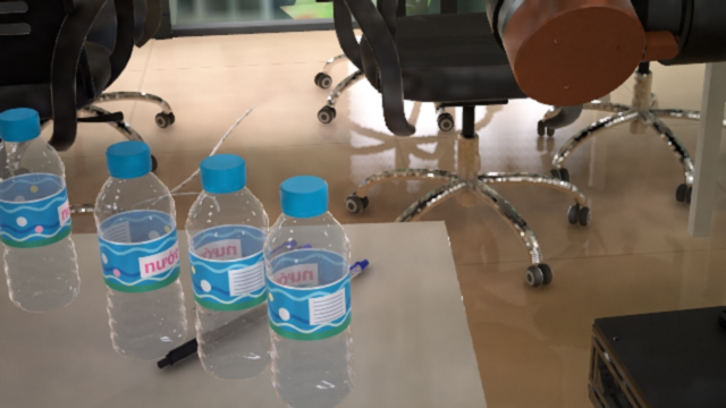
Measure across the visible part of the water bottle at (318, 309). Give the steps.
True size ≈ 5.6 cm
Edge pixels: (267, 311), (351, 308)
Size in pixels = √((351 - 267)² + (311 - 308)²) = 84 px
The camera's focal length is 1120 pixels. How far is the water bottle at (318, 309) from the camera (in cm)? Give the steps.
Depth = focal length · true size / size in pixels = 1120 · 5.6 / 84 = 74.7 cm
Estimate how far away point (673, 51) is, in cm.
102.9
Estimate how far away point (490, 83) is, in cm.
235.4
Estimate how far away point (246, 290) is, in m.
0.78
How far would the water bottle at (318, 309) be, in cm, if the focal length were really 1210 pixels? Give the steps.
Depth = focal length · true size / size in pixels = 1210 · 5.6 / 84 = 80.7 cm
